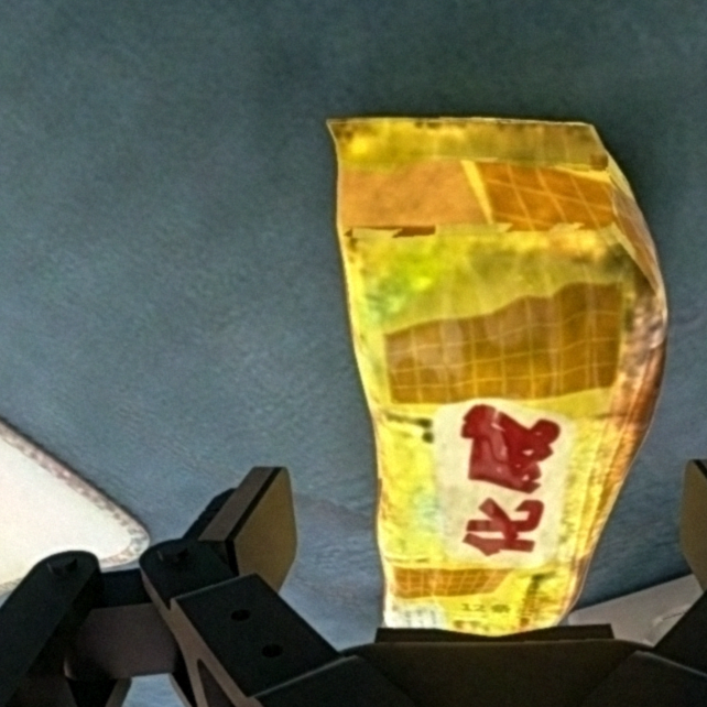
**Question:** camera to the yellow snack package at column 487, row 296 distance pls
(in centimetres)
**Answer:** 12

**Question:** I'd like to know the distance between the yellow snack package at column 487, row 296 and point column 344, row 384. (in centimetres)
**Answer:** 9

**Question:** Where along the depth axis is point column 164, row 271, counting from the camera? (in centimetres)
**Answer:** 18

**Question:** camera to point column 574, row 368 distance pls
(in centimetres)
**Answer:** 13

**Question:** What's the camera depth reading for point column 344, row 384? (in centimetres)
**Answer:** 20

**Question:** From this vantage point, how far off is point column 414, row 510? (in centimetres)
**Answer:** 16

